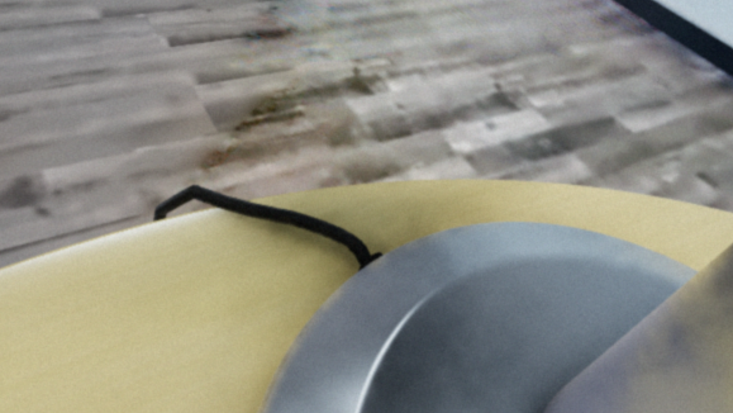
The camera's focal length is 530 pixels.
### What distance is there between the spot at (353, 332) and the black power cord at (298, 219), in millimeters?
roughly 50 mm

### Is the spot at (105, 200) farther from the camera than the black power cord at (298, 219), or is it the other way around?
the spot at (105, 200)

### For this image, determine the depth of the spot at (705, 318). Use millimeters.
roughly 63 mm

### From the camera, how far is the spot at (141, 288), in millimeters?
roughly 145 mm

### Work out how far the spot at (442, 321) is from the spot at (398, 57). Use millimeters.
roughly 1613 mm

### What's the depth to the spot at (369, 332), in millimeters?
roughly 115 mm

